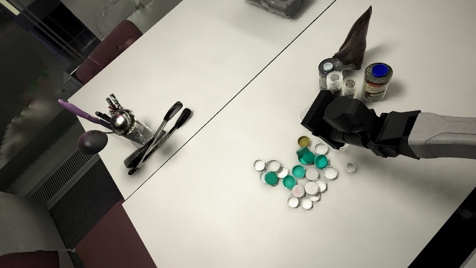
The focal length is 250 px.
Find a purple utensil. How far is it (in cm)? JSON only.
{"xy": [69, 106], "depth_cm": 84.3}
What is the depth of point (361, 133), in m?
0.49
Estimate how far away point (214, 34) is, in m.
1.21
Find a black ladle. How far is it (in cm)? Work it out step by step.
Pixel: (95, 140)
Edges: (95, 129), (95, 153)
Size in the image = 153 − 129 = 24 px
True size ≈ 7.7 cm
Distance from the camera = focal length × true size / size in the image = 250 × 7.7 / 24 = 80.2 cm
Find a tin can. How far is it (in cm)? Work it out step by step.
Pixel: (372, 92)
Edges: (367, 101), (382, 62)
Size in the image = √((382 − 367)² + (101 − 62)²) = 42 px
True size ≈ 12.9 cm
Distance from the camera = focal length × true size / size in the image = 250 × 12.9 / 42 = 76.8 cm
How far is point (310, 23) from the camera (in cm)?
105.7
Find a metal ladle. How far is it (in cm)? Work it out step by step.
Pixel: (124, 123)
Edges: (113, 131), (133, 111)
Size in the image = √((133 − 113)² + (131 − 111)²) = 28 px
True size ≈ 8.4 cm
Distance from the camera = focal length × true size / size in the image = 250 × 8.4 / 28 = 75.0 cm
